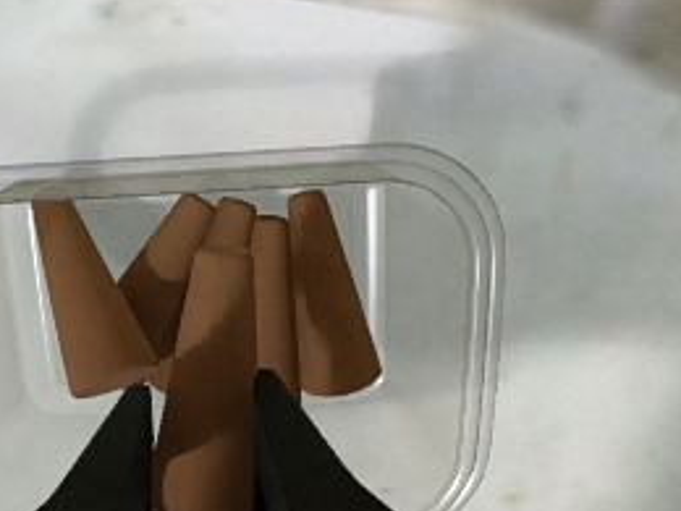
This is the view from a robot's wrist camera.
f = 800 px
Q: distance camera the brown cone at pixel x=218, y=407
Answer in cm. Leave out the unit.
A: 10.2
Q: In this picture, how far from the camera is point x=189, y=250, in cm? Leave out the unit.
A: 15.0
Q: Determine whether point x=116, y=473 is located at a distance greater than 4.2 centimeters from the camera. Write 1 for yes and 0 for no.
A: 1
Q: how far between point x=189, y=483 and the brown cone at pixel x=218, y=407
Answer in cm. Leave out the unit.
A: 1.1
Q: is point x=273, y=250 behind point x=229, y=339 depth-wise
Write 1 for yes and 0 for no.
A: 1
